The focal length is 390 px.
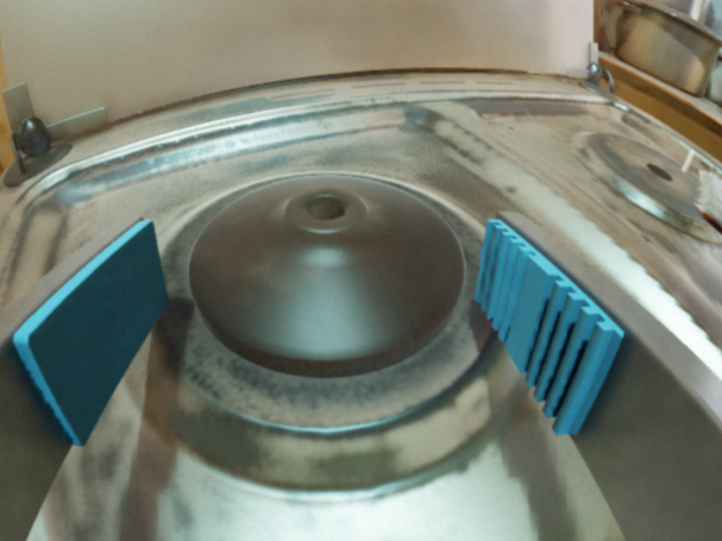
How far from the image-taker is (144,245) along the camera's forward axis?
7.3 centimetres

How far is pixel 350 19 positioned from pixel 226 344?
0.224 meters

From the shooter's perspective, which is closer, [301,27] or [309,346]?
[309,346]

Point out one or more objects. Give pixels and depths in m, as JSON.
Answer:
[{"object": "dark burner cap", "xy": [303, 264], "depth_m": 0.092}]

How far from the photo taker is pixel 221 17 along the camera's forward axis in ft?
0.597

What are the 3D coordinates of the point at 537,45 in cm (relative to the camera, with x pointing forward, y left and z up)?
(28.9, -16.1, 20.8)

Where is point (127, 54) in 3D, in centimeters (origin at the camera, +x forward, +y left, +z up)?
(16.6, 12.9, 12.4)

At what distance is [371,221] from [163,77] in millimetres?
172

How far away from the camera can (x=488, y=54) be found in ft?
0.895

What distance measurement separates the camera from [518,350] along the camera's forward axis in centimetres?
6.7

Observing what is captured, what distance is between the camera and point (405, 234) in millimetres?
104

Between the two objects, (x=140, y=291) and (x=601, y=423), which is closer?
(x=601, y=423)

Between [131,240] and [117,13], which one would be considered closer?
[131,240]

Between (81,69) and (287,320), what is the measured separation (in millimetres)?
201

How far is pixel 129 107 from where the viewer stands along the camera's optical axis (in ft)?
0.591

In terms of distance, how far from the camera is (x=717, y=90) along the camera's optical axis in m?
0.427

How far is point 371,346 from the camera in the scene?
0.084 m

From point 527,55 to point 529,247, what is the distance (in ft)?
1.036
